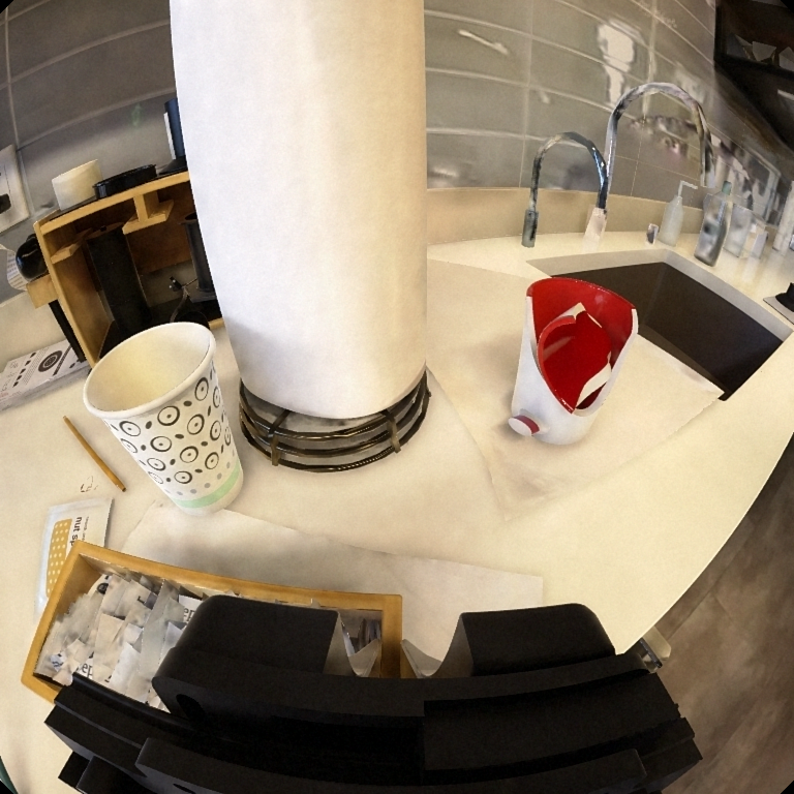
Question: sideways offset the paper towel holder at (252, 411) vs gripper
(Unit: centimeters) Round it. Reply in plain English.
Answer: The side-to-side move that centers the gripper on the paper towel holder at (252, 411) is 11 cm left.

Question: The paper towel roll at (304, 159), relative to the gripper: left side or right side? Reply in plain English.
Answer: Relative to the end effector, the paper towel roll at (304, 159) falls on the left.

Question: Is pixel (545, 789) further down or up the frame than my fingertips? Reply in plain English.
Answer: In the frame, pixel (545, 789) appears further down.

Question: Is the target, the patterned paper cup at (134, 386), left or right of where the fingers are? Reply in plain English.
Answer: The lateral correction needed for the patterned paper cup at (134, 386) is to the left.

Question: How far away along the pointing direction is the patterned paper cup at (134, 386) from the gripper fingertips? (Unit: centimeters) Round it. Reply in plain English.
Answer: Projected onto the approach axis, the distance from the fingertips to the patterned paper cup at (134, 386) comes to 11 cm.

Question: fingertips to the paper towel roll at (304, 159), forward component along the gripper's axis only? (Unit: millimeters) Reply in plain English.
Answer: Counting only the direction the gripper points, the paper towel roll at (304, 159) is ahead of the jaw tips by 60 mm.

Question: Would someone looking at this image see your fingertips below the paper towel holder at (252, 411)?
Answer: Yes.

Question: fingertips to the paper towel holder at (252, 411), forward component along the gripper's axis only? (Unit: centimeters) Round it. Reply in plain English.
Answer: Along the tool axis, the paper towel holder at (252, 411) sits beyond the tool tip by 16 cm.

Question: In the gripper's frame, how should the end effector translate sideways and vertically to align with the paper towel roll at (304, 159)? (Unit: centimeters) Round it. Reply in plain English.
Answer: In the end effector's frame, pointing the fingers straight at the paper towel roll at (304, 159) calls for a shift of 4 cm left and 20 cm up.

